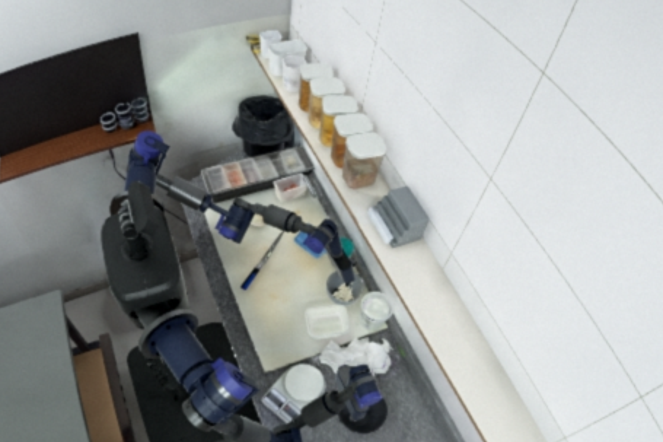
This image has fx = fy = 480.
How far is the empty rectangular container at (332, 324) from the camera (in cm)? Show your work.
Real size: about 15.7 cm
Edges: (306, 325), (347, 318)
Size in the image = sqrt((347 - 306)^2 + (325 - 318)^2) = 42 px
Distance = focal length * real size / size in the image = 480 * 15.7 / 42 = 179.4 cm
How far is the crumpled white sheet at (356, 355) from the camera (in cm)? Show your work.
Real size: about 25.5 cm
Edges: (320, 352), (390, 358)
Size in the image = sqrt((390 - 320)^2 + (358 - 352)^2) = 70 px
Distance = focal length * real size / size in the image = 480 * 25.5 / 70 = 174.9 cm
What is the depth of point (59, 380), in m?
1.549
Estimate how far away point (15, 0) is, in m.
1.251
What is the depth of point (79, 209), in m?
2.175
